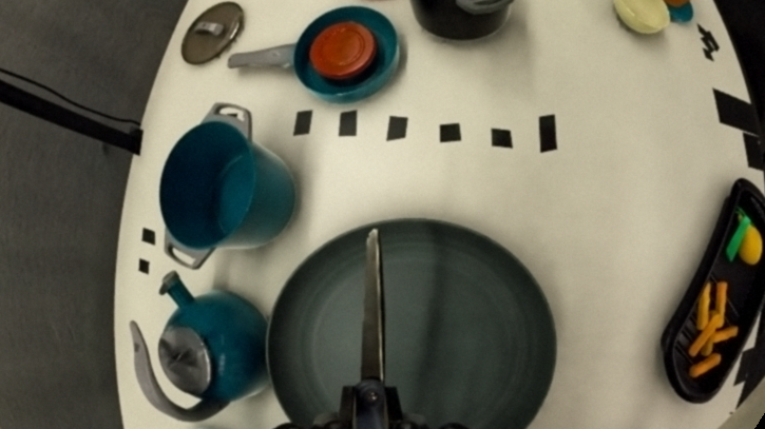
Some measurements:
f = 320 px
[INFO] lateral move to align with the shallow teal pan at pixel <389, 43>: 0.9 in right.
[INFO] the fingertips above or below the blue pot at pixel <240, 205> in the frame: Below.
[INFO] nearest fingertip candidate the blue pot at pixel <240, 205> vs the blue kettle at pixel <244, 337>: The blue kettle.
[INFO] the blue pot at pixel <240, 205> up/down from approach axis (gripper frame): 4.6 in up.
